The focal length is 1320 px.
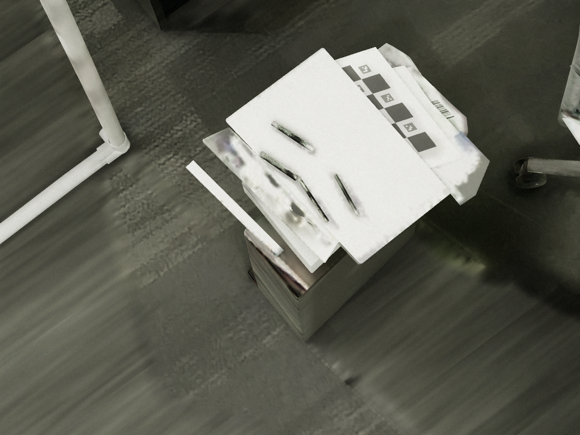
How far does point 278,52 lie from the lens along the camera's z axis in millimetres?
2795

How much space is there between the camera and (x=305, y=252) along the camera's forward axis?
2.086 m

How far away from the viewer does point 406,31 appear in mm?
2798

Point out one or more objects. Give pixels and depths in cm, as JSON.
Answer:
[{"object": "white flat slab", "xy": [374, 133], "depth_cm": 207.4}]

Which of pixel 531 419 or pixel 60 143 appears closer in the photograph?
pixel 531 419

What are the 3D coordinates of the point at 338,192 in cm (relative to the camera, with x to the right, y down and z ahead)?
(7.5, -3.8, 205.0)

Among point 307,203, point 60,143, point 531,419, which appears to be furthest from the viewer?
point 60,143

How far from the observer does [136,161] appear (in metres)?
2.747

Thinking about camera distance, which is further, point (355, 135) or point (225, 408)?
point (225, 408)

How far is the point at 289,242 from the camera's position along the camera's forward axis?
209.5 cm

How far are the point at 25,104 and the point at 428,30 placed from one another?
86.4cm

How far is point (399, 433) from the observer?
2.594m

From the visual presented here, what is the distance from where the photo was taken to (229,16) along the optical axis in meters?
2.819

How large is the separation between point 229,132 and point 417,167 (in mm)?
301

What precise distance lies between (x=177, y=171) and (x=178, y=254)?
174 millimetres

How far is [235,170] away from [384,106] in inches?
10.08

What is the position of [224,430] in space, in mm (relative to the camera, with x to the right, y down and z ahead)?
(-130, 420, 2606)

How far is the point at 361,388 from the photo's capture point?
8.586 ft
